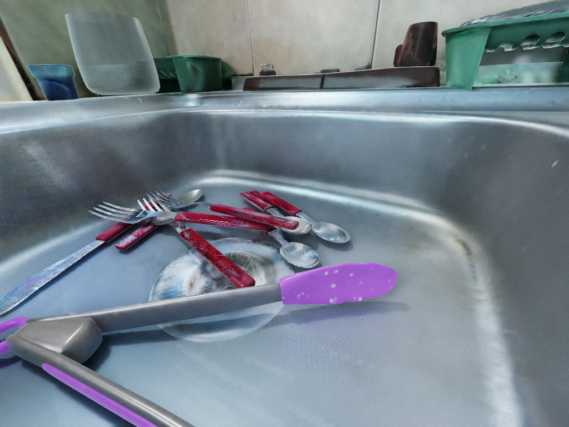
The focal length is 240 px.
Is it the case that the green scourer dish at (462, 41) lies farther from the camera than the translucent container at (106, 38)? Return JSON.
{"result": false}
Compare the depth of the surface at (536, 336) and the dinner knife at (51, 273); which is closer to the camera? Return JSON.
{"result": "surface at (536, 336)"}
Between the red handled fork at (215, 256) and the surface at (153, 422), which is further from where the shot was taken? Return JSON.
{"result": "red handled fork at (215, 256)"}
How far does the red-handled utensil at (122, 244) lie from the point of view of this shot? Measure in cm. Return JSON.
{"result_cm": 22.4}
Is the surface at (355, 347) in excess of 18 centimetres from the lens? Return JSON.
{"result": false}
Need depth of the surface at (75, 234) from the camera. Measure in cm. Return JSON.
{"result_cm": 25.0}
